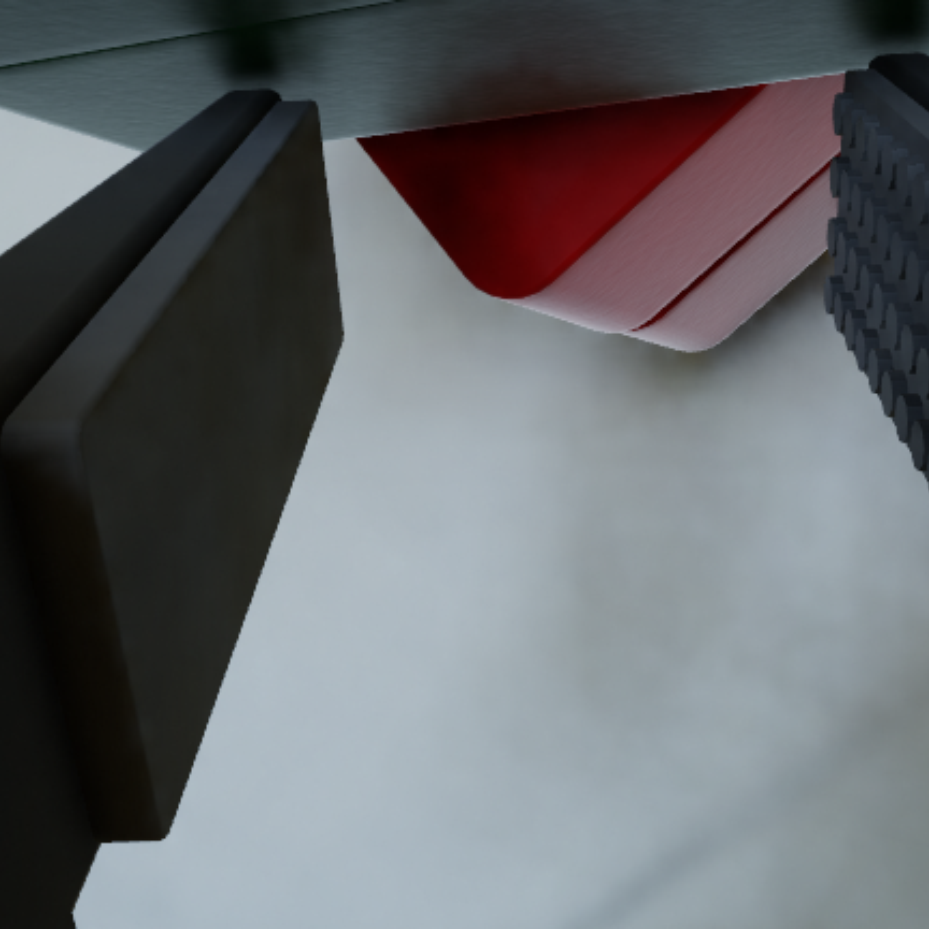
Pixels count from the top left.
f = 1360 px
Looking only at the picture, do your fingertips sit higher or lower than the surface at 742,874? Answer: higher
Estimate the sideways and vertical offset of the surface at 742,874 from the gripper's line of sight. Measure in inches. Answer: right by 1.1, then down by 4.4
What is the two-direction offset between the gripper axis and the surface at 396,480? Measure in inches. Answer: left by 1.0, then down by 2.7
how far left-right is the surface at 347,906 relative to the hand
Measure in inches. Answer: left by 1.3
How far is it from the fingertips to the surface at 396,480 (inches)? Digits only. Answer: 4.5
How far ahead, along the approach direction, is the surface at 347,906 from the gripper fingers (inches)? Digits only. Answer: 2.3
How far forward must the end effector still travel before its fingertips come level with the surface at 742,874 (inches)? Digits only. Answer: 1.7
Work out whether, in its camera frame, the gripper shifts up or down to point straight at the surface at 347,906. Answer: down
